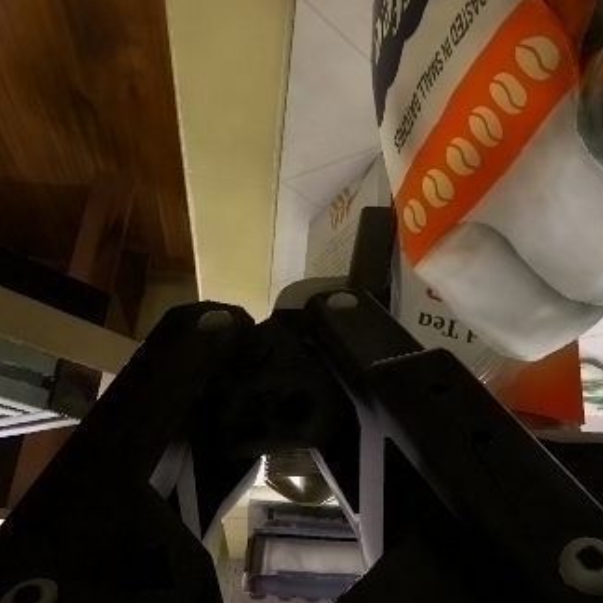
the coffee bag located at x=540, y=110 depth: 15 centimetres
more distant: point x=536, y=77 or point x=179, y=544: Point x=536, y=77
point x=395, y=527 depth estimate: 10 centimetres
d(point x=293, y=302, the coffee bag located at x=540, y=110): 7 centimetres
